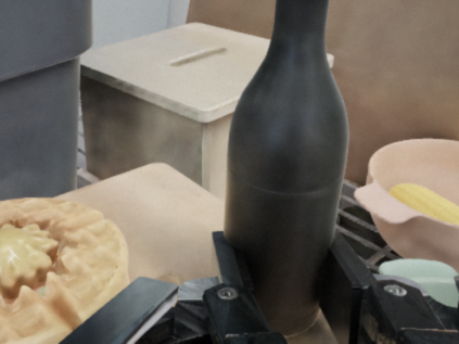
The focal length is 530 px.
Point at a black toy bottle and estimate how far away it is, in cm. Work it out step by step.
Position in the image: (276, 215)
Opposite edges: (229, 136), (348, 148)
Span in the image = sqrt((348 - 229)^2 + (148 - 136)^2) = 120 px
True span ≈ 3.0 cm
Distance = focal length * true span / span in the image = 530 * 3.0 / 120 = 13.2 cm
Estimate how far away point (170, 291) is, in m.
0.12
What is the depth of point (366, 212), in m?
1.01
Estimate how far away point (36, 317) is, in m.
0.14
